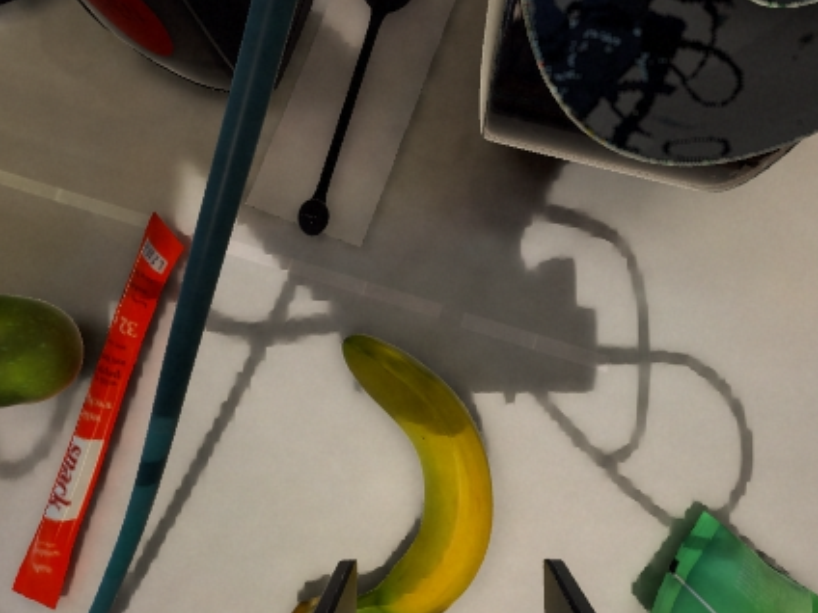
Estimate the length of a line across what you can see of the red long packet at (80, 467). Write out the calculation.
Physical size ≈ 25.4 cm
Edges: (33, 599), (167, 225)
Size in the image = sqrt((167 - 33)^2 + (599 - 225)^2) = 397 px
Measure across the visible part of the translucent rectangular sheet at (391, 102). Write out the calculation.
Physical size ≈ 4.0 cm
Edges: (359, 90), (412, 111)
Size in the image = sqrt((412 - 359)^2 + (111 - 90)^2) = 57 px
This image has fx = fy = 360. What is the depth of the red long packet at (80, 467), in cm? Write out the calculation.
Depth = focal length * physical size / size in the image = 360 * 25.4 / 397 = 23.0 cm
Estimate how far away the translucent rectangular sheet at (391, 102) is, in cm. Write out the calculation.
Depth = focal length * physical size / size in the image = 360 * 4.0 / 57 = 25.3 cm
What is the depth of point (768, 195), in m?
0.24
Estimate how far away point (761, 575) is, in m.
0.20
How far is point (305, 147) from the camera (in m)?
0.24
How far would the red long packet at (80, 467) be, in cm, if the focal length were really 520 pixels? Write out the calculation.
Depth = focal length * physical size / size in the image = 520 * 25.4 / 397 = 33.3 cm
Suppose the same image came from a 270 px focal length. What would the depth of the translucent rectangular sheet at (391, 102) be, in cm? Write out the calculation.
Depth = focal length * physical size / size in the image = 270 * 4.0 / 57 = 18.9 cm
